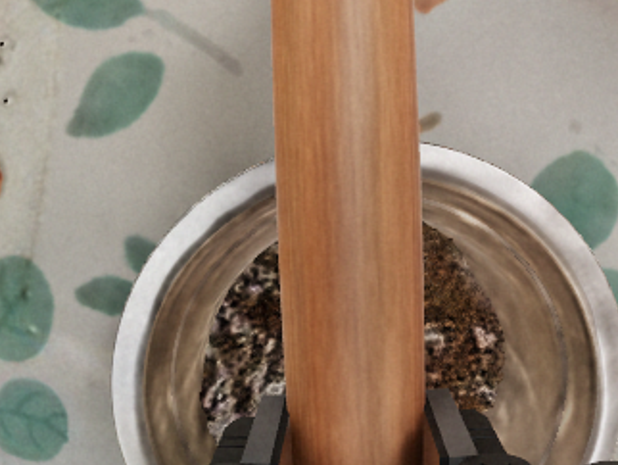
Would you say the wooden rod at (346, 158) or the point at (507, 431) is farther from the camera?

point at (507, 431)

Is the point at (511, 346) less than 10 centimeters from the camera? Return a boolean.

False

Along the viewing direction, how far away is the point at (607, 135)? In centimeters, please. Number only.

21.1

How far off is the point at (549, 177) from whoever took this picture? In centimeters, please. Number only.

21.4

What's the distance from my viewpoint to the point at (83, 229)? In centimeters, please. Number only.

22.1

